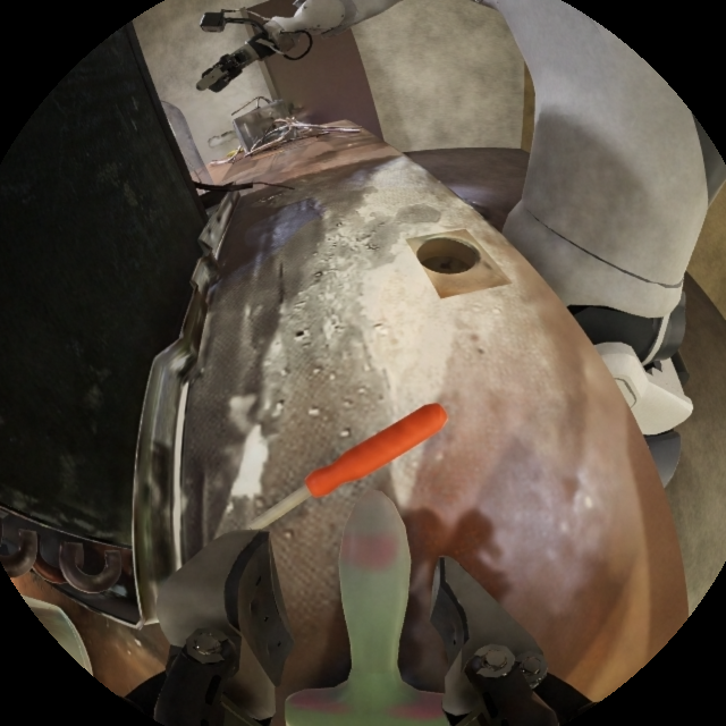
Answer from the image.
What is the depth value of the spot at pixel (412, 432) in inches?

4.9 inches.

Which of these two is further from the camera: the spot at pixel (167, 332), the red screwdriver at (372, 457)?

The spot at pixel (167, 332).

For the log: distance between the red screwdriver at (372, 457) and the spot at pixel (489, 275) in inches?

6.3 inches.

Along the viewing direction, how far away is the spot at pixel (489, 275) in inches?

7.6 inches.

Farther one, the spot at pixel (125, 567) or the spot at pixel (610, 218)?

The spot at pixel (610, 218).

